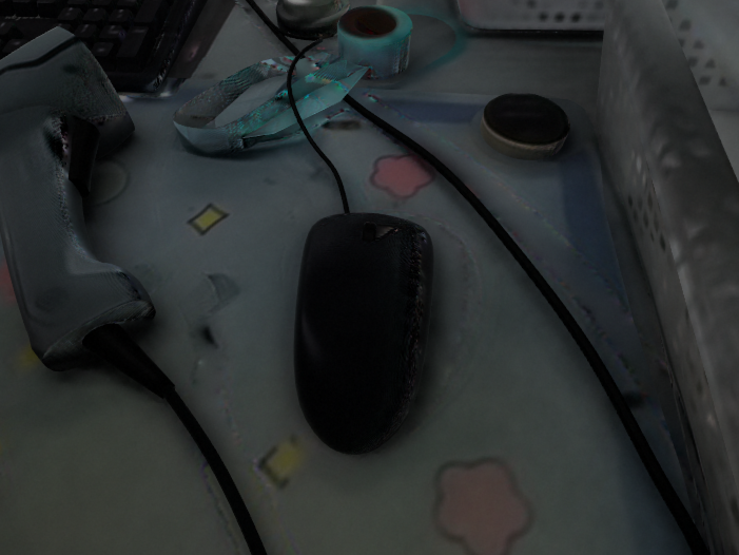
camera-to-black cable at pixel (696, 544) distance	169 mm
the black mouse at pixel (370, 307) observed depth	192 mm
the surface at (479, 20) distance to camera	365 mm
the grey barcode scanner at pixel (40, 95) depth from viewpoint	228 mm
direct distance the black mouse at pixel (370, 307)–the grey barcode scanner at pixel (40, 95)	197 mm
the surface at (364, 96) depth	320 mm
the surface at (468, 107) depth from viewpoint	317 mm
